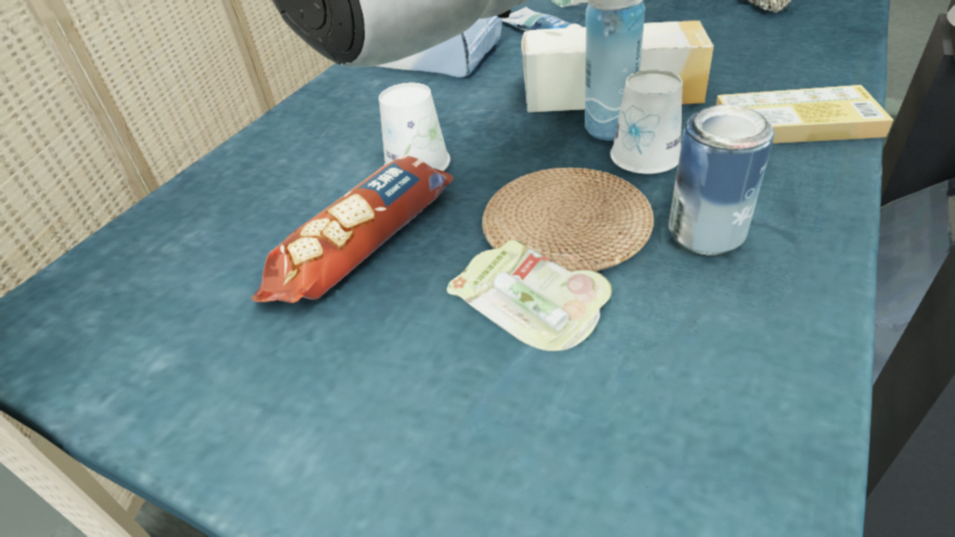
I want to know how far the white paper cup at <654, 104> is from the blue can at <701, 192>. I need it in millimeters. 138mm
What length does the red biscuit pack at <311, 246> have, in millimeters? 195mm
How long do you think the blue can at <701, 192> is, in millimeters? 125mm
